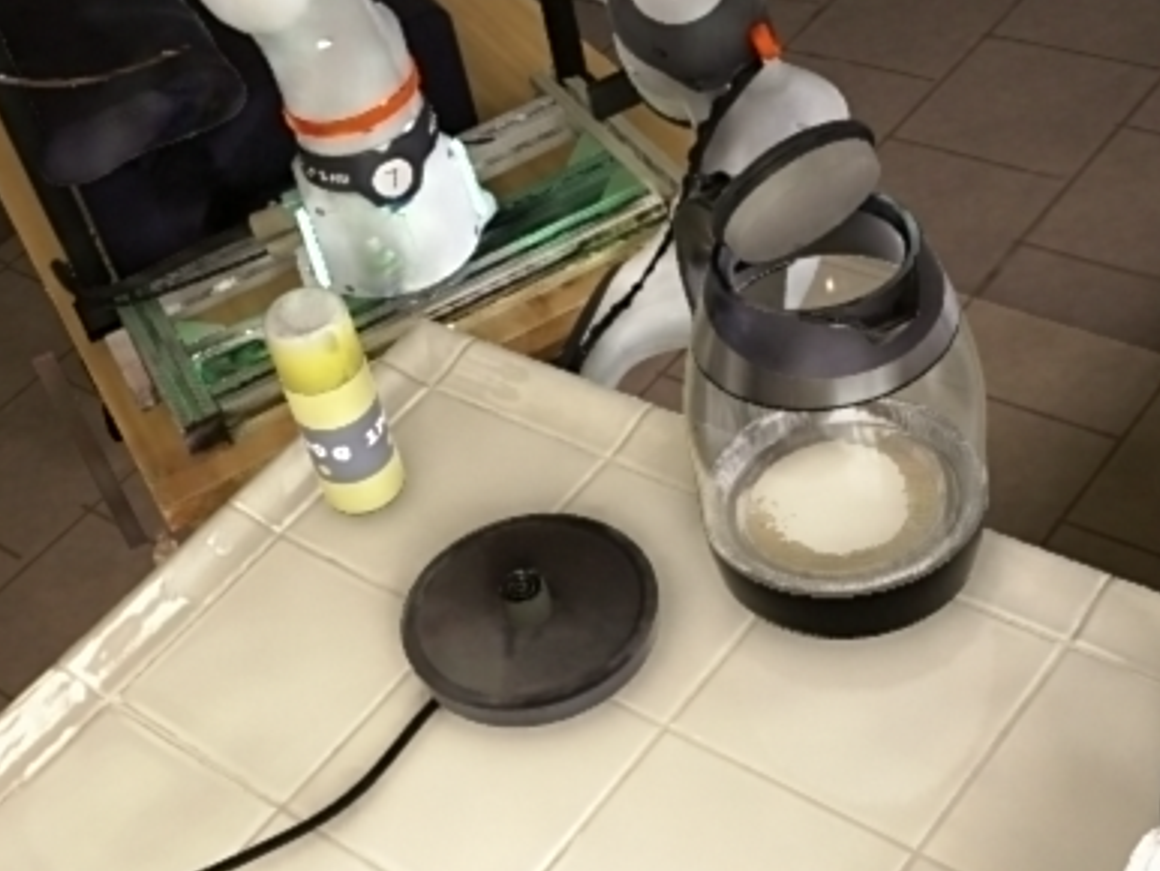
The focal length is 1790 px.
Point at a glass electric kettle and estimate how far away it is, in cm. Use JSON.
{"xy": [885, 527], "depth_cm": 91.6}
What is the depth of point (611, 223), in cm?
157.2
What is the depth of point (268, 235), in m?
1.63
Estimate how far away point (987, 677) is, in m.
0.94
